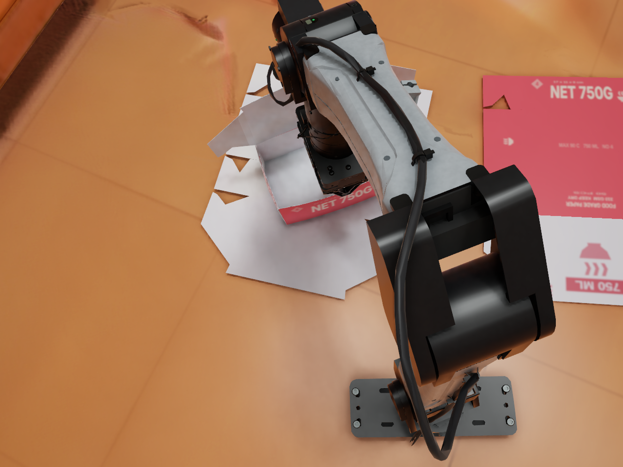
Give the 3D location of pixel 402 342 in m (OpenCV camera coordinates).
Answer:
(0.044, 0.053, 0.276)

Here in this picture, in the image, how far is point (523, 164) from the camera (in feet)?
2.679

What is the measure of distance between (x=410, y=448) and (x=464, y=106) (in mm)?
504

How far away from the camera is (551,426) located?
69.7 cm

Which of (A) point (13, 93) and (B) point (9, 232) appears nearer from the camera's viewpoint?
(B) point (9, 232)

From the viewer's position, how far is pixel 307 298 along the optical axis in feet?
2.574

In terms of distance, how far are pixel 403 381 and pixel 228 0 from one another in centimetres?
73.8

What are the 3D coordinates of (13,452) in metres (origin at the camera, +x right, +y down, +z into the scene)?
(-0.396, 0.291, 0.750)

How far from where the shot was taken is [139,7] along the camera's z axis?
1.002 meters

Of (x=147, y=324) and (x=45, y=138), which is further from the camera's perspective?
(x=45, y=138)

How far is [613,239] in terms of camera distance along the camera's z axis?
2.514 ft

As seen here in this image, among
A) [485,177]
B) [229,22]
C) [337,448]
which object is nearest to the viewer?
[485,177]

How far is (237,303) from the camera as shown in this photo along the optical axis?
792 mm

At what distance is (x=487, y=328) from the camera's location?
13.30 inches

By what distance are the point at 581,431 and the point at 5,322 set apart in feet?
2.598

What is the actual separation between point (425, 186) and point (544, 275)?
88 millimetres

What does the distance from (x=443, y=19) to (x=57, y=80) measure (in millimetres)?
658

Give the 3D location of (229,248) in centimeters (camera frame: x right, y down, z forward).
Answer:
(-11.8, 2.1, 81.4)

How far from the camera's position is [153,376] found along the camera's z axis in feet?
2.519

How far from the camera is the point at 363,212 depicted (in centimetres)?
81.4

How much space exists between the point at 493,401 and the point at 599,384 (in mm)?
140

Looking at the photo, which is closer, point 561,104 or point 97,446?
point 97,446

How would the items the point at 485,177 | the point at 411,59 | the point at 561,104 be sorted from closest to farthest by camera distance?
the point at 485,177 → the point at 561,104 → the point at 411,59
